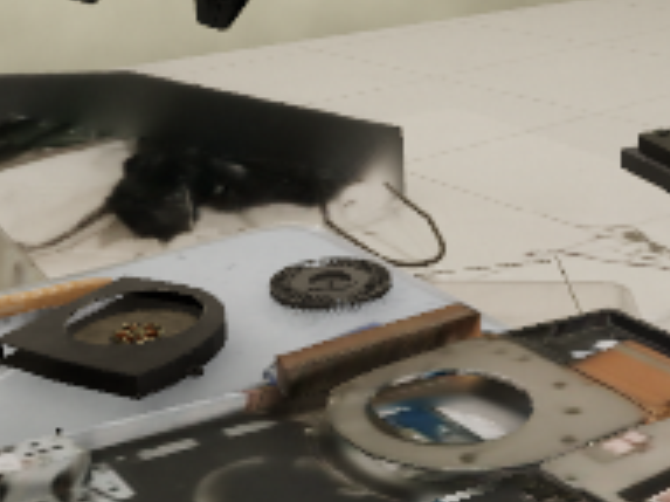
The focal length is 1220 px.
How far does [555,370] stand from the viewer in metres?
0.417

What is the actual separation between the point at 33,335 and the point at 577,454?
0.272 meters

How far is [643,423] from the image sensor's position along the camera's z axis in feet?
1.246

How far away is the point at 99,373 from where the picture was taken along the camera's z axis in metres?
0.520

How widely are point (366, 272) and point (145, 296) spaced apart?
10.7cm

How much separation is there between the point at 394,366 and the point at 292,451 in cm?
5.1

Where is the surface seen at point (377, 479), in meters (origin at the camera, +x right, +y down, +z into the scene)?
(0.013, 0.070, 0.381)

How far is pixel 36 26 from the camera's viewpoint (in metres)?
2.421

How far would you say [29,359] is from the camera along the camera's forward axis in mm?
538

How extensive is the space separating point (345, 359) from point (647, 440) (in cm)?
11.3

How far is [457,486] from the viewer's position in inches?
14.85

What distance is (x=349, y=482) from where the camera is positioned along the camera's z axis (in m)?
0.379

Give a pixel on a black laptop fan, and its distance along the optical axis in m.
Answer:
(194, 331), 0.530 m

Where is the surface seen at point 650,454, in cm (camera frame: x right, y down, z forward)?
(9.0, 5.8, 35.2)

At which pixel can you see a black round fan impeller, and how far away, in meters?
[289,282], 0.591 meters

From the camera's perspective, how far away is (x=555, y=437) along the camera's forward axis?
14.79 inches
